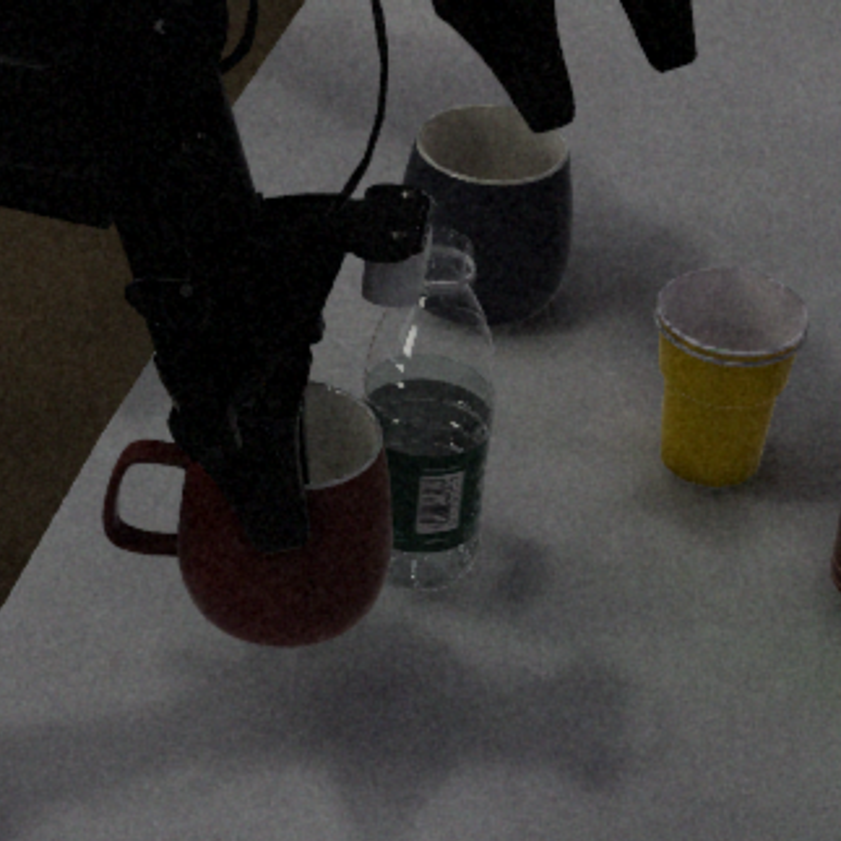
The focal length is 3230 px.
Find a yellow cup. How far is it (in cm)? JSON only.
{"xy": [714, 425], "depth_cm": 154.3}
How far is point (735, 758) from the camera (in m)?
1.415
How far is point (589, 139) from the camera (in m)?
1.821
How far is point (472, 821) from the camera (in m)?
1.374
